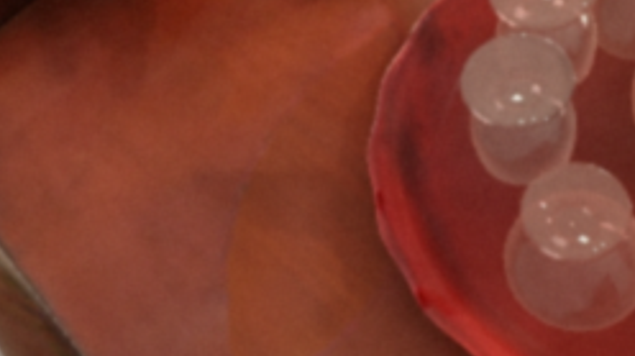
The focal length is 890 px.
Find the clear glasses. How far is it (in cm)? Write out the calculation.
Pixel: (595, 275)
Endpoints: (537, 174), (607, 325)
Apparent span = √((607 − 537)² + (325 − 174)²) = 166 px
True span ≈ 9.8 cm
Depth = focal length × true span / apparent span = 890 × 9.8 / 166 = 52.5 cm
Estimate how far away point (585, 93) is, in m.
0.594
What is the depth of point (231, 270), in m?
0.589
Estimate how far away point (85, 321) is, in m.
0.593
